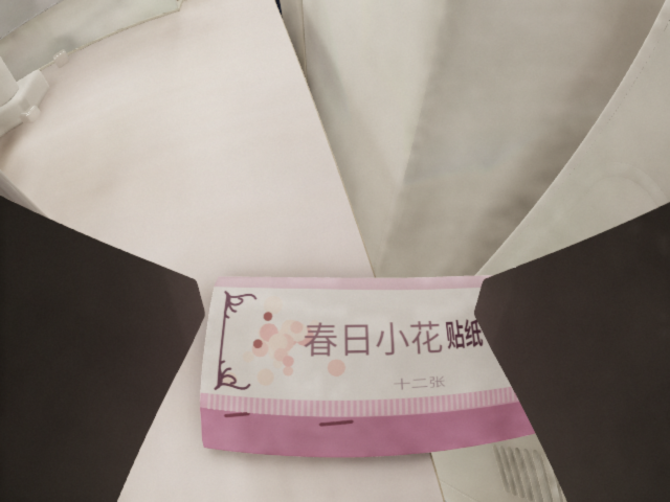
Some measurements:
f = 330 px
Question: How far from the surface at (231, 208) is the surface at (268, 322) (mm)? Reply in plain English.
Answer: I get 57 millimeters.

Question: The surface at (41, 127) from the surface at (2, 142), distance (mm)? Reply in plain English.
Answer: I get 63 millimeters.

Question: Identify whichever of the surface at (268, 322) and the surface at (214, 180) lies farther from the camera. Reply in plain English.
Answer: The surface at (214, 180) is farther.

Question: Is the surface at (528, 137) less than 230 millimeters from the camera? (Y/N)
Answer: Y

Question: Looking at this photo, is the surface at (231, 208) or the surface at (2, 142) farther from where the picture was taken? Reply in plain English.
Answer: Looks like the surface at (2, 142).

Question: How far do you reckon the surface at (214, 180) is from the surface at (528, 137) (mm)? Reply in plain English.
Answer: Looks like 166 millimeters.

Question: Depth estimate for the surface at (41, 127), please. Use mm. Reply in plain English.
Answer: Estimated at 184 millimeters.

